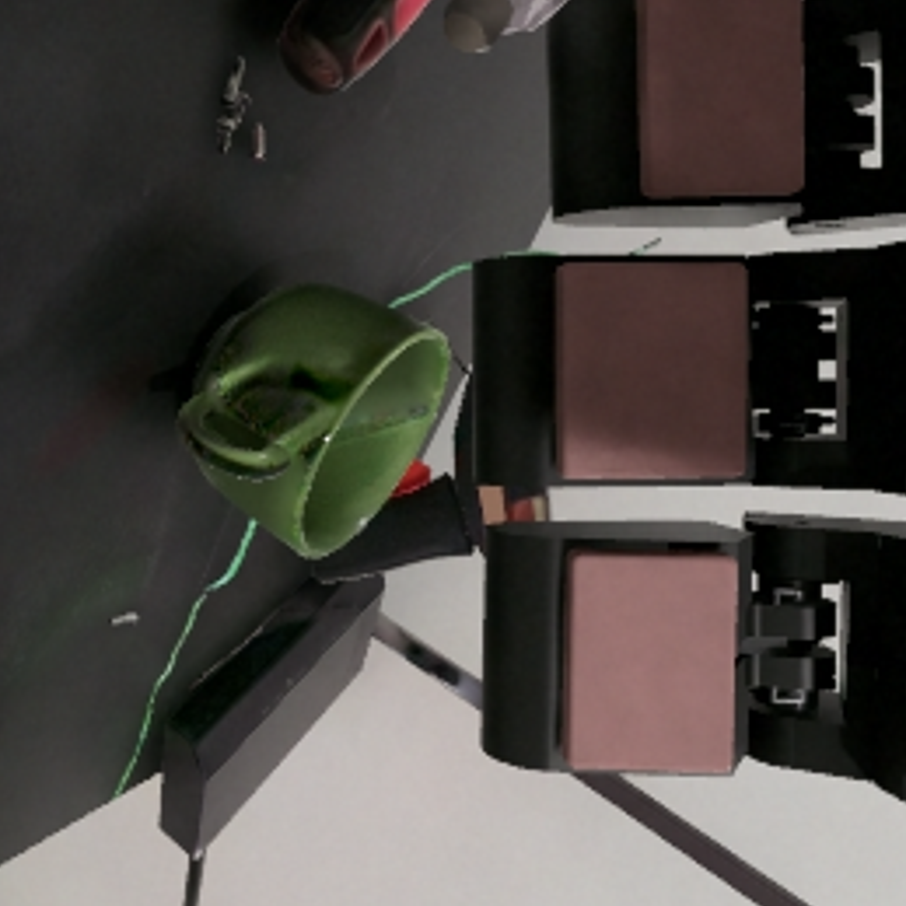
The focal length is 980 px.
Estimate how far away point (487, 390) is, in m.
0.111
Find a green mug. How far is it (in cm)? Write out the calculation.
Position in the image: (271, 376)
Edge pixels: (240, 507), (378, 301)
Apparent size = sqrt((378 - 240)^2 + (507 - 301)^2) = 248 px
Physical size ≈ 8.8 cm
Depth = focal length * physical size / apparent size = 980 * 8.8 / 248 = 34.8 cm
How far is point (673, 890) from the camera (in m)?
0.616
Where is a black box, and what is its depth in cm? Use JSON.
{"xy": [243, 711], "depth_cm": 52.8}
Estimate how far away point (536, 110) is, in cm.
52.2
